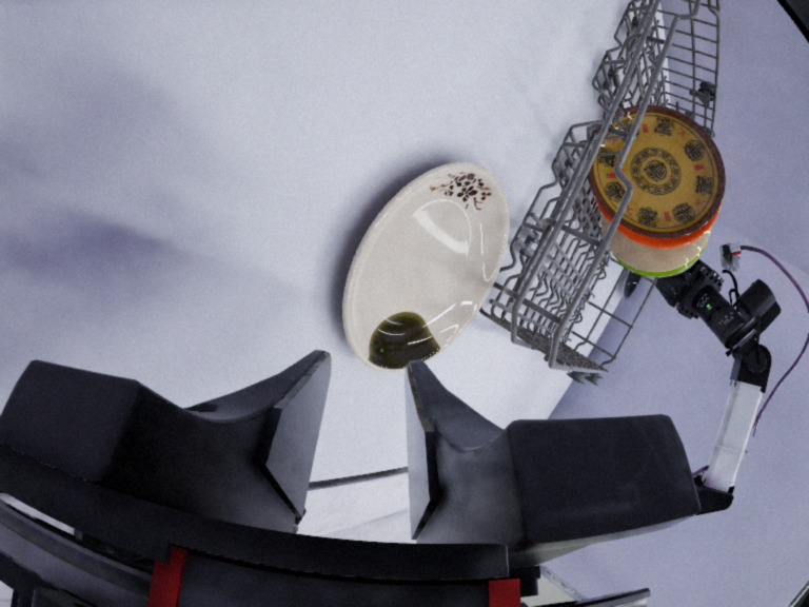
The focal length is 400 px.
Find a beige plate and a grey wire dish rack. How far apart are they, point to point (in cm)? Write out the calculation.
Beige plate: pixel (389, 301), depth ≈ 26.2 cm
Grey wire dish rack: pixel (552, 351), depth ≈ 24.8 cm
Offset in the image plane ≈ 11.3 cm
Depth offset = 26.2 − 24.8 = 1.4 cm
Distance = √(offset in the image plane² + depth offset²) = √(11.3² + 1.4²) = 11.4 cm
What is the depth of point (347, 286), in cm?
20.9
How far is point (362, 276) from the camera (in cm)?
23.0
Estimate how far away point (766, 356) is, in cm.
43.5
